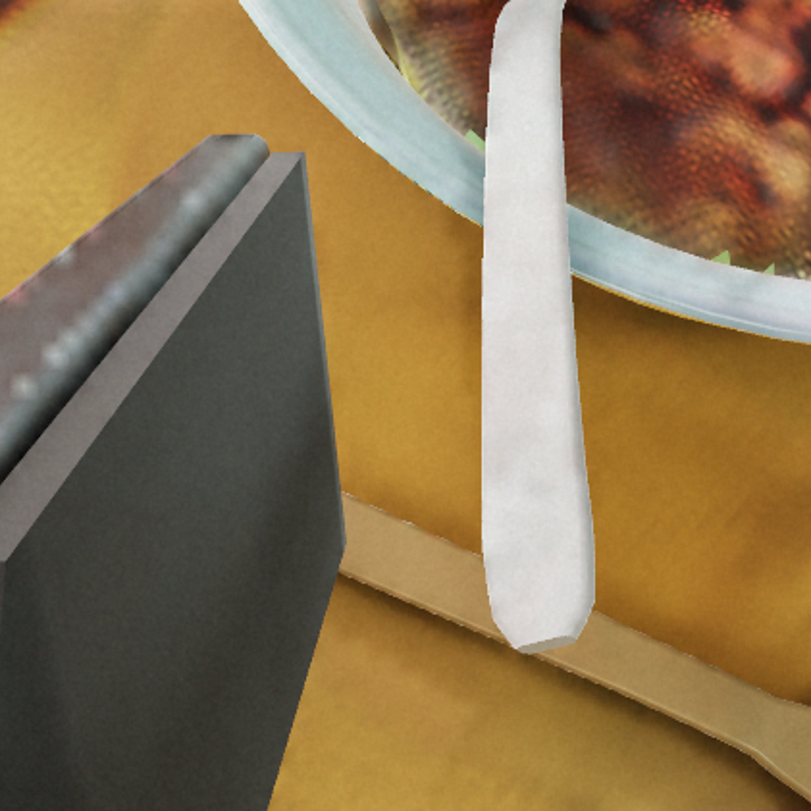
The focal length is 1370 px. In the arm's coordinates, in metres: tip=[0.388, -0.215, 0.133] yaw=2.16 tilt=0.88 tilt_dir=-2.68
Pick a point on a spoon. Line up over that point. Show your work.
Spoon: pixel (526, 141)
Spot straight below the gripper: (556, 532)
Gap right in the picture ≈ -0.002 m
Gap up in the picture ≈ 0.049 m
Picture right, in the arm's axes = (cos(yaw), sin(yaw)) = (cos(2.16), sin(2.16)) = (-0.556, 0.831)
Picture up, in the arm's axes = (-sin(yaw), cos(yaw)) = (-0.831, -0.556)
Move = gap right × picture right + gap up × picture up = -0.002 × (-0.556, 0.831) + 0.049 × (-0.831, -0.556) = (-0.040, -0.029) m
Goal = tip + move = (0.388, -0.215) + (-0.040, -0.029) = (0.348, -0.244) m
Length of the move = √((-0.040)² + (-0.029)²) = 0.049 m
Lined up to begin with (within 0.02 m)? 0.049 ≥ 0.02, so no
